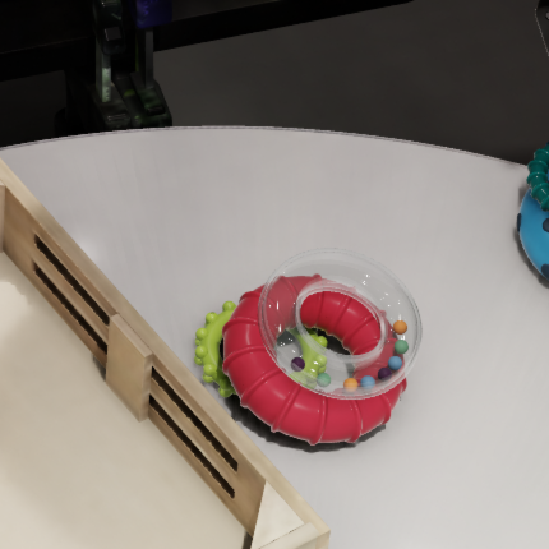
Operator: How far is the point at [485, 171] from me, looking through this camera?
Robot: 5.9 feet
Operator: What is the direct line distance between the clear ring at [300, 351] and the point at [485, 171]?
Robot: 0.7 feet
Operator: How far does the clear ring at [300, 351] lie from the point of view of this shot?
Robot: 5.4 feet
Operator: How distant is the point at [474, 350] from the point at [429, 255]?
Robot: 0.2 feet
Operator: I want to know how far the point at [429, 255] is from the camera.
Robot: 5.8 feet
Operator: What's the z-distance of the point at [497, 299] from the camera?
Robot: 5.7 feet
Operator: What depth would a depth sensor at the camera report for the point at [474, 350]?
Robot: 5.7 feet
